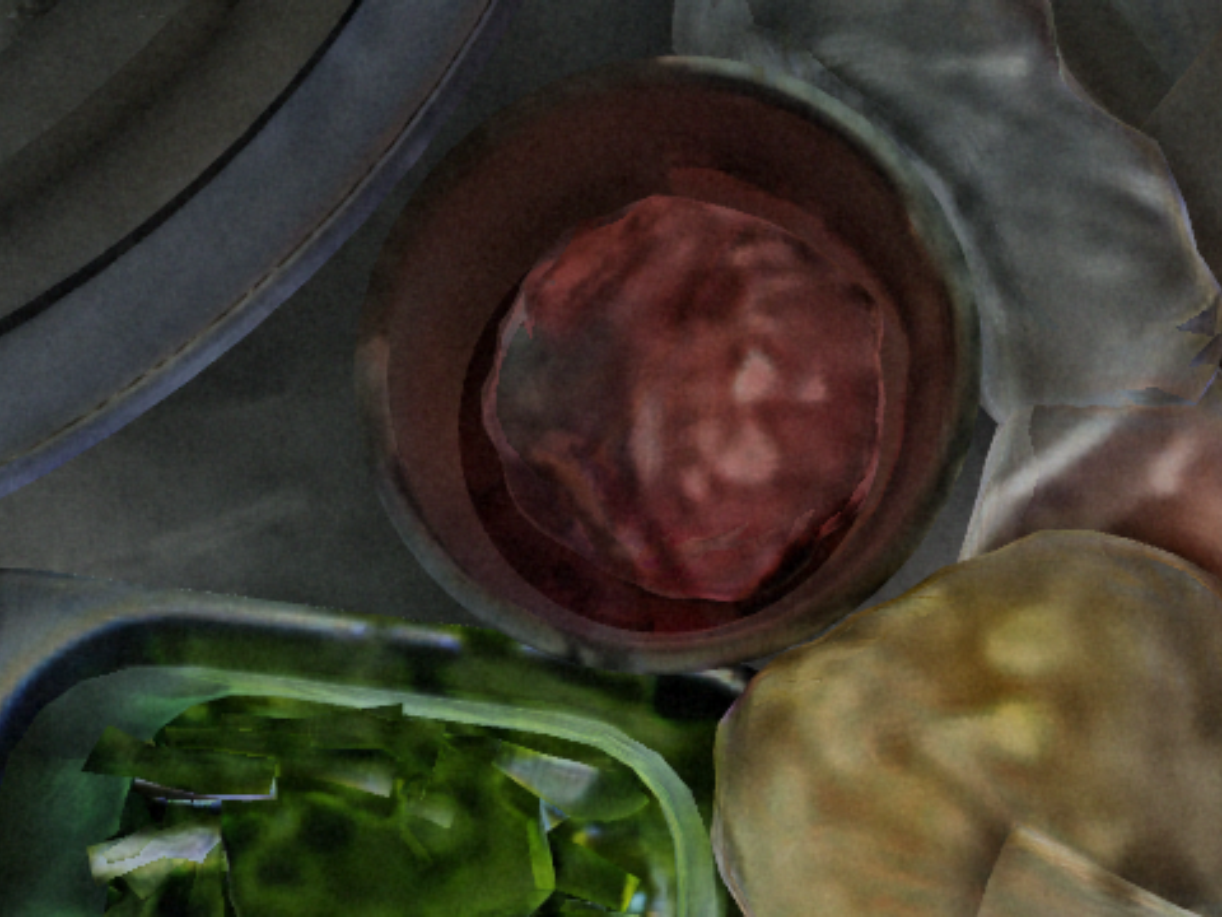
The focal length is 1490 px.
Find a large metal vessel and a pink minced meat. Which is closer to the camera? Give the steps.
Large metal vessel: at (232, 278), depth ≈ 18.6 cm
Pink minced meat: at (640, 350), depth ≈ 30.0 cm
Depths: 18.6 < 30.0
Answer: large metal vessel
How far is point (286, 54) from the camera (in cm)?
19.4
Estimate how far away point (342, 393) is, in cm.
34.4
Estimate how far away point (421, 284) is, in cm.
29.1
